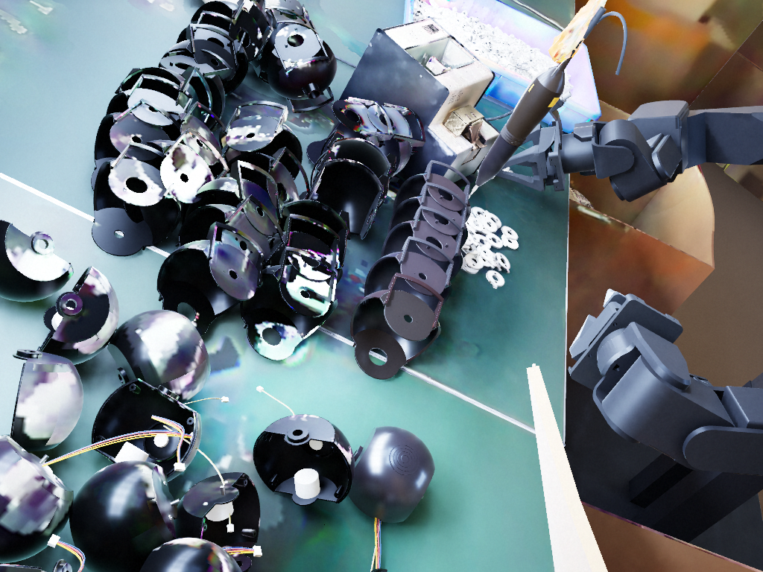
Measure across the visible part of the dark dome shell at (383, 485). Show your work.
Actual size ≈ 8.8 cm
Edges: (369, 516), (408, 431)
Size in pixels = √((408 - 369)² + (516 - 431)²) = 94 px
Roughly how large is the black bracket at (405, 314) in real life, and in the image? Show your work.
Actual size ≈ 11.3 cm
Edges: (354, 356), (435, 290)
Size in pixels = √((435 - 354)² + (356 - 290)²) = 104 px
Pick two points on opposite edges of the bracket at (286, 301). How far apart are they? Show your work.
Actual size ≈ 11.2 cm
Edges: (248, 340), (327, 262)
Size in pixels = √((327 - 248)² + (340 - 262)²) = 111 px
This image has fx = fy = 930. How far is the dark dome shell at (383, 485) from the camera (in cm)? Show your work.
Distance from the camera = focal length · actual size / size in pixels = 930 · 8.8 / 94 = 87.1 cm
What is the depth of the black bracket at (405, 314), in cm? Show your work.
Distance from the camera = focal length · actual size / size in pixels = 930 · 11.3 / 104 = 101.0 cm
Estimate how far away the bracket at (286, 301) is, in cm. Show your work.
Distance from the camera = focal length · actual size / size in pixels = 930 · 11.2 / 111 = 93.8 cm
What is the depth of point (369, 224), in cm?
106.0
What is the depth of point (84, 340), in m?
0.776
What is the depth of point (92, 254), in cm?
92.7
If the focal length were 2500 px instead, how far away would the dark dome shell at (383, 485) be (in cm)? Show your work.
Distance from the camera = focal length · actual size / size in pixels = 2500 · 8.8 / 94 = 234.0 cm
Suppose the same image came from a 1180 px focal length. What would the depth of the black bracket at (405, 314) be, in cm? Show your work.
Distance from the camera = focal length · actual size / size in pixels = 1180 · 11.3 / 104 = 128.2 cm
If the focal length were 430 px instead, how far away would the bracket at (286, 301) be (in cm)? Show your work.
Distance from the camera = focal length · actual size / size in pixels = 430 · 11.2 / 111 = 43.4 cm
